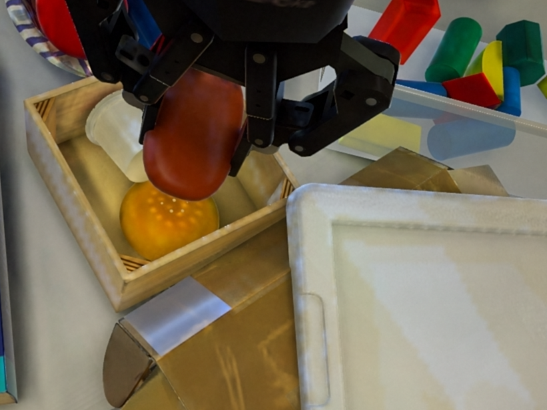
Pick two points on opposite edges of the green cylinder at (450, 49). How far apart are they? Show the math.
Actual size ≈ 2.9 cm
Endpoints: (439, 44), (470, 60)
Size in the image = sqrt((470 - 439)^2 + (60 - 44)^2) = 35 px
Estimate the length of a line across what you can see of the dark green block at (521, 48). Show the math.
Actual size ≈ 5.4 cm
Endpoints: (515, 22), (530, 84)
Size in the image = sqrt((530 - 515)^2 + (84 - 22)^2) = 64 px
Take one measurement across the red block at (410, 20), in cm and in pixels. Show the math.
Actual size ≈ 3.8 cm
Endpoints: (389, 4), (427, 33)
Size in the image = sqrt((427 - 389)^2 + (33 - 4)^2) = 48 px
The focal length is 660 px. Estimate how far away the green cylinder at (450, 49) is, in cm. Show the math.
Depth = focal length * actual size / size in the image = 660 * 2.9 / 35 = 54.7 cm
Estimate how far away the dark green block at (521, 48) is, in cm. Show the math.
Depth = focal length * actual size / size in the image = 660 * 5.4 / 64 = 55.7 cm
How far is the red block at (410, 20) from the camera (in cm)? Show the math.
Depth = focal length * actual size / size in the image = 660 * 3.8 / 48 = 52.2 cm
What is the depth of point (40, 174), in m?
0.448
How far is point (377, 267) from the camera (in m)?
0.411
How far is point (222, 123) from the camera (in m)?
0.335
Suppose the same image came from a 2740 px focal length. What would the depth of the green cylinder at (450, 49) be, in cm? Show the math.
Depth = focal length * actual size / size in the image = 2740 * 2.9 / 35 = 227.0 cm
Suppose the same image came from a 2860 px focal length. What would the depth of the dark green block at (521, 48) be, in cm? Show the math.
Depth = focal length * actual size / size in the image = 2860 * 5.4 / 64 = 241.3 cm
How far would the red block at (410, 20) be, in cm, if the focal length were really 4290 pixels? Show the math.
Depth = focal length * actual size / size in the image = 4290 * 3.8 / 48 = 339.6 cm
